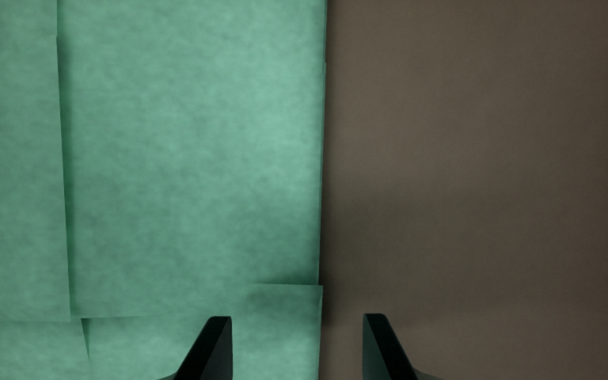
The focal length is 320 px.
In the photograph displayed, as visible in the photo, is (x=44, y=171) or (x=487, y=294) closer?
(x=44, y=171)

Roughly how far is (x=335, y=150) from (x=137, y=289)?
0.077 meters

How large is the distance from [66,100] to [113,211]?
0.034 meters

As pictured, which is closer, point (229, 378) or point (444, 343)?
point (229, 378)

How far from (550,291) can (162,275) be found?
5.16 inches

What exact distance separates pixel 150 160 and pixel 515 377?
0.145m

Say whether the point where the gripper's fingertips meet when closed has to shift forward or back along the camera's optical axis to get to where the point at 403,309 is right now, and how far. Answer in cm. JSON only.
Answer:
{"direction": "forward", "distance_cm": 1.7}

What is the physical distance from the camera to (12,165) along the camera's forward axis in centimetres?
8.9

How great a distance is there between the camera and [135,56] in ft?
0.306

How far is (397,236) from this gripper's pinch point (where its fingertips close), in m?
0.048

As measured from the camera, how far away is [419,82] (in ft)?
0.350

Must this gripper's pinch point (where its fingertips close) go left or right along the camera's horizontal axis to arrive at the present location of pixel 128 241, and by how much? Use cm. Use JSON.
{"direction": "left", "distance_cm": 5.1}

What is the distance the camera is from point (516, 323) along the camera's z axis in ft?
0.376

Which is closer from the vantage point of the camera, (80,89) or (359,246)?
(80,89)

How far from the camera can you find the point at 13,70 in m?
0.086

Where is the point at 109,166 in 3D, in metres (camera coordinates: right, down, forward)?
(-0.057, -0.007, 0.095)

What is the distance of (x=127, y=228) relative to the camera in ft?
0.321

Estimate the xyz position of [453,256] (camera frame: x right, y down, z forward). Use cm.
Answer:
(5.2, 2.3, 11.2)

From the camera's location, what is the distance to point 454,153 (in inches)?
4.29

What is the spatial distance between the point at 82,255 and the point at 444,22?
134 mm

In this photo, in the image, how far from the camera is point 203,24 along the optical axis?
0.313 ft

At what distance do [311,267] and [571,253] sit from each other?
0.296 ft

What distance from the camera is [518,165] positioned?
0.109m

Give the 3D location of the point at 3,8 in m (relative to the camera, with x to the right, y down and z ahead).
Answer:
(-0.079, -0.048, 0.086)

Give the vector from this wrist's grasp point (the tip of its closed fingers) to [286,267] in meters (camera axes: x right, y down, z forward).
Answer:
(-0.004, -0.020, 0.010)
